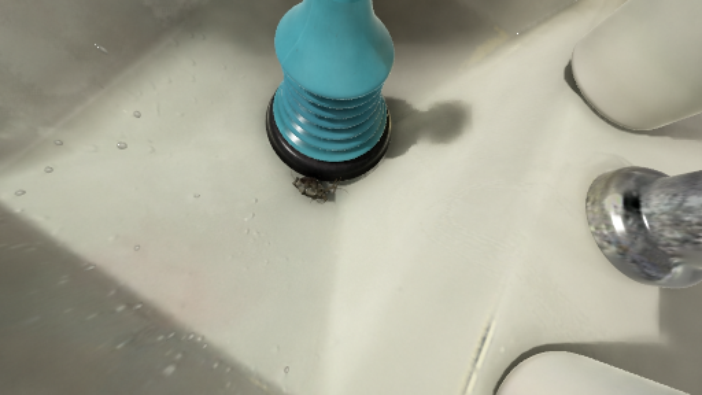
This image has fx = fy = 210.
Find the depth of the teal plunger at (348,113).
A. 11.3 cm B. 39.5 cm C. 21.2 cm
A.
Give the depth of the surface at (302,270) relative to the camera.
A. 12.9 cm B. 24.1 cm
A.
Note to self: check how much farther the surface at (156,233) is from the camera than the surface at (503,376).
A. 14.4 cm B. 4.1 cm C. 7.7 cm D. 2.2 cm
B.
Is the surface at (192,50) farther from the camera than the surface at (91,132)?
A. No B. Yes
B.
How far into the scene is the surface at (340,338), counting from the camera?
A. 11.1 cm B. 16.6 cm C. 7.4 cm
A.
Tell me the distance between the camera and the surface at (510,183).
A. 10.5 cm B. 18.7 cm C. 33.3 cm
A.
